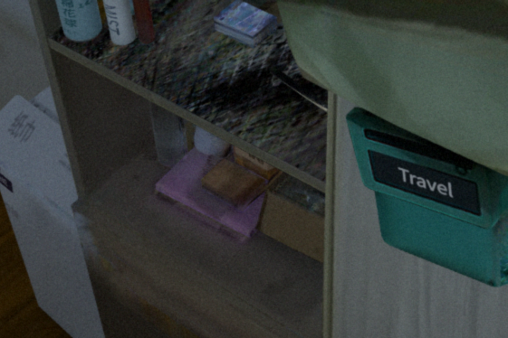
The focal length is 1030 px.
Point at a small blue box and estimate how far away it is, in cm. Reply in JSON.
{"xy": [252, 23], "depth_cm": 125.5}
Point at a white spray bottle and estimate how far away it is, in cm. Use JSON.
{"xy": [122, 12], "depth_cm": 124.1}
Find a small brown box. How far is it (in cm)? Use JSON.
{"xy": [238, 192], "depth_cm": 147.9}
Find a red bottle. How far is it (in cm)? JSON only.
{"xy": [145, 25], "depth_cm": 125.5}
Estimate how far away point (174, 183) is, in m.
1.527
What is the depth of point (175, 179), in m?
1.532
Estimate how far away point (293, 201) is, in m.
1.406
